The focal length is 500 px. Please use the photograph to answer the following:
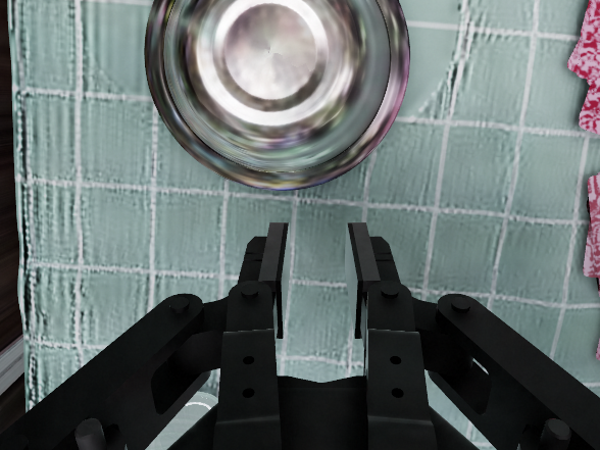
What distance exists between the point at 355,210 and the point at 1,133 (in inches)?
18.46

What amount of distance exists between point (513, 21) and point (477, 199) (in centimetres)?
9.2

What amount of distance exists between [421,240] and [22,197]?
0.220m

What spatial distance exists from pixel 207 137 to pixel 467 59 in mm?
137

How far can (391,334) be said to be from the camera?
0.118 m

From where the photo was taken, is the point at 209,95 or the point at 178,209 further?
the point at 178,209

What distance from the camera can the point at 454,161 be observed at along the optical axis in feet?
0.870

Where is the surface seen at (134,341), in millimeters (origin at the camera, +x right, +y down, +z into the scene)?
(-40, 28, 124)

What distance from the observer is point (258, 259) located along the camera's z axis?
0.163 metres

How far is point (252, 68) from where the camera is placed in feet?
0.694

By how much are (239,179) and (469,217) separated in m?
0.127

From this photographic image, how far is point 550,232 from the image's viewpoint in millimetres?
271

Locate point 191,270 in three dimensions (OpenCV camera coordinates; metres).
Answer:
(-0.061, 0.026, 0.284)

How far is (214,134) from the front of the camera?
0.228 meters

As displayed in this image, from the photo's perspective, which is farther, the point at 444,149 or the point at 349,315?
the point at 349,315

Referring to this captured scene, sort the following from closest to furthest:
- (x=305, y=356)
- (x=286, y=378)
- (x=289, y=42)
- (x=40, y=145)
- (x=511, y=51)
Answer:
(x=286, y=378) → (x=289, y=42) → (x=511, y=51) → (x=40, y=145) → (x=305, y=356)

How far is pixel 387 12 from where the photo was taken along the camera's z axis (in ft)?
0.796

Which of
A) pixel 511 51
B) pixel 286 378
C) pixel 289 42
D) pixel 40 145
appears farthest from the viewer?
pixel 40 145

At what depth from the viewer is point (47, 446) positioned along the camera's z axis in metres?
0.100

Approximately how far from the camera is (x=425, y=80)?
0.839ft

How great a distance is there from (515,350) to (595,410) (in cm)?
2.0

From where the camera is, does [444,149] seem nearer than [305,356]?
Yes

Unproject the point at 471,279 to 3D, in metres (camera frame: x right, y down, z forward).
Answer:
(0.097, 0.030, 0.282)
